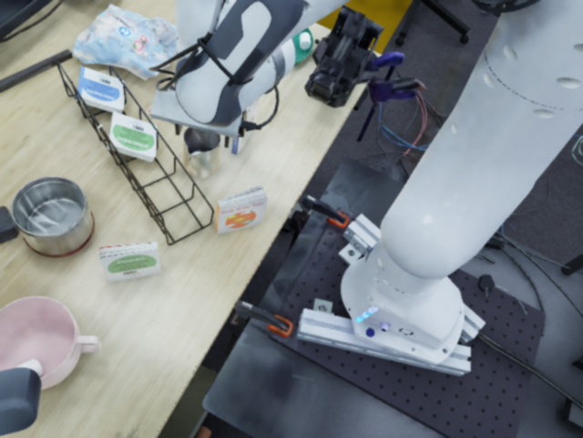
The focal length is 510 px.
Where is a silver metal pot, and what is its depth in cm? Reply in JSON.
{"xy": [52, 221], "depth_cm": 88.5}
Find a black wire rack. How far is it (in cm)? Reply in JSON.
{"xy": [127, 176], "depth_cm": 92.5}
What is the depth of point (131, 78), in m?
1.10
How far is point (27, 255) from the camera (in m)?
0.88
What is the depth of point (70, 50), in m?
1.11
